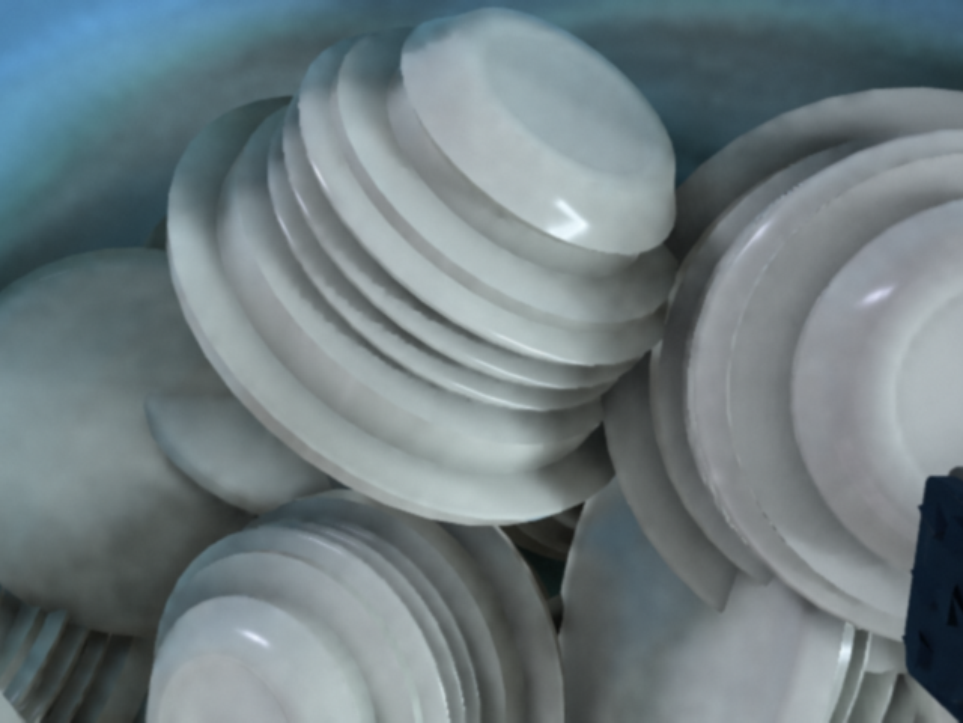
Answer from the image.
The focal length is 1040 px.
Along its own axes, the gripper should go toward point (914, 38) by 7.8 centimetres right and 5.3 centimetres up.
Only counting the approach direction, point (74, 356) is forward of the fingertip plane by 11.4 centimetres.
With the gripper as reference, point (747, 681) sits to the right.
